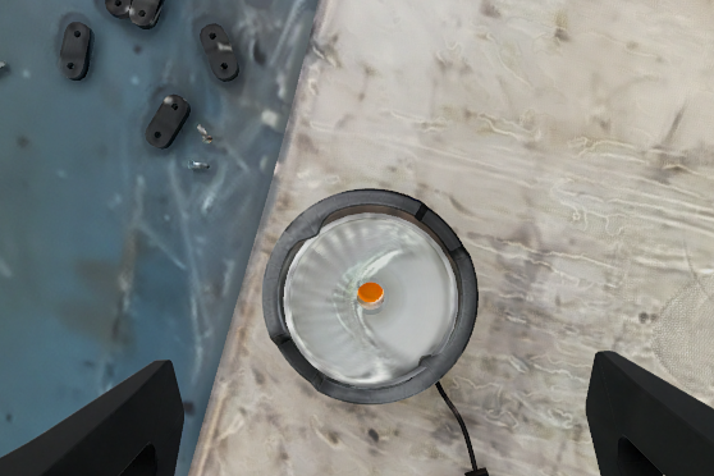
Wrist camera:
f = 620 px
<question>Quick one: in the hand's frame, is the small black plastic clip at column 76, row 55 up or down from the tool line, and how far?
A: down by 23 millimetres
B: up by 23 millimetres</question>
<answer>B</answer>
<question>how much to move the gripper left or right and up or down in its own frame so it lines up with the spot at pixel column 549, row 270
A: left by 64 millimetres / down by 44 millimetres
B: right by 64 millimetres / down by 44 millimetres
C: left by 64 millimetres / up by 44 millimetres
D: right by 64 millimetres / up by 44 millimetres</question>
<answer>B</answer>
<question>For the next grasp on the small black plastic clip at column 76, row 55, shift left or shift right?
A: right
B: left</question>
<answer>B</answer>
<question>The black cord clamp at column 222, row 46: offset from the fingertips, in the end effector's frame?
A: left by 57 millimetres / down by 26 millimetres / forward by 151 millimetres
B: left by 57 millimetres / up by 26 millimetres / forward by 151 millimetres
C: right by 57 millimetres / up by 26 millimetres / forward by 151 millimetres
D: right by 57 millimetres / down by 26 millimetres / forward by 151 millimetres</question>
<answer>B</answer>
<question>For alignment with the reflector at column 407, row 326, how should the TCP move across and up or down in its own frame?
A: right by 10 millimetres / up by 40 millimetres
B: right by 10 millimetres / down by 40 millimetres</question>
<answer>B</answer>
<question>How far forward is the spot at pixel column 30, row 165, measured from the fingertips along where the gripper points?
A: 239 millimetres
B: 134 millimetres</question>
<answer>B</answer>
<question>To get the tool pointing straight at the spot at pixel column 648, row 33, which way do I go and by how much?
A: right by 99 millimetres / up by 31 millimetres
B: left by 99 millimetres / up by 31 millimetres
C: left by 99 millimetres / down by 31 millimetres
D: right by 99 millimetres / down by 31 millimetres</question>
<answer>A</answer>
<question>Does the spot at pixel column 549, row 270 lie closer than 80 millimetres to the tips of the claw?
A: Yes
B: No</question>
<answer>B</answer>
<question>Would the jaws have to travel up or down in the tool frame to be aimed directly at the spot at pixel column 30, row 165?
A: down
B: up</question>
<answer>A</answer>
